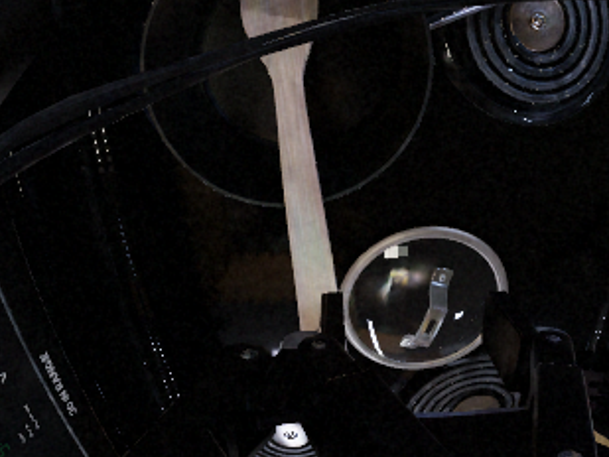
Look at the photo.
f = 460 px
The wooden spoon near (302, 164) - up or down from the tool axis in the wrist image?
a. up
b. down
a
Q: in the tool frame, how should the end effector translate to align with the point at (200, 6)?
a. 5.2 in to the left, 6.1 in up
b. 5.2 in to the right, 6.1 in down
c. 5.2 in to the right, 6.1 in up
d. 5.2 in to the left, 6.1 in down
a
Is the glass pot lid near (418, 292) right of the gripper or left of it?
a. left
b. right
b
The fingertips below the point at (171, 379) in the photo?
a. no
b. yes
a
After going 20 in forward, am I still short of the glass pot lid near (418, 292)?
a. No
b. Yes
a
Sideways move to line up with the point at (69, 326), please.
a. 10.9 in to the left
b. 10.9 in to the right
a
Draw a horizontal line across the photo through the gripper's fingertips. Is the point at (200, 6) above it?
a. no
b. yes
b
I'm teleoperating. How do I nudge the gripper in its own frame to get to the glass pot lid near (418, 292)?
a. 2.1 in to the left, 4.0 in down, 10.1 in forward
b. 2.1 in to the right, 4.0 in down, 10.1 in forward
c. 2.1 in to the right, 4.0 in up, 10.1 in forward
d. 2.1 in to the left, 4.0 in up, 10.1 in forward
b
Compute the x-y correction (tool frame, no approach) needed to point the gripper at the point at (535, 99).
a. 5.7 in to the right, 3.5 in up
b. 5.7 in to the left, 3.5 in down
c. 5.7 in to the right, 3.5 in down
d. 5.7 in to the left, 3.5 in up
a
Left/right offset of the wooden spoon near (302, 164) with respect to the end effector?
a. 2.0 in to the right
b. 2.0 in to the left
b
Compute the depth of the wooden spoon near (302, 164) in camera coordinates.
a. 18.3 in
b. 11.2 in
b
